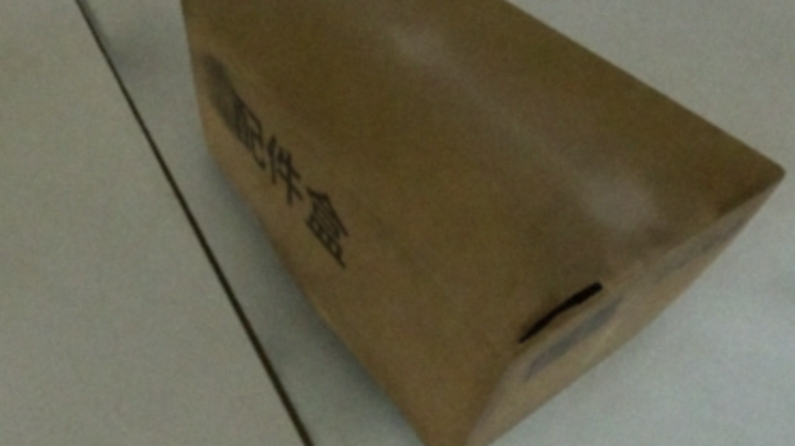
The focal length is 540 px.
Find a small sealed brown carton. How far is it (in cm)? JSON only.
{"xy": [491, 209], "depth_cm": 13.7}
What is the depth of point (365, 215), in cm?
13.7
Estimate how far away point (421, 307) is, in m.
0.131
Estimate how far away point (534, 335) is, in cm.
11.5
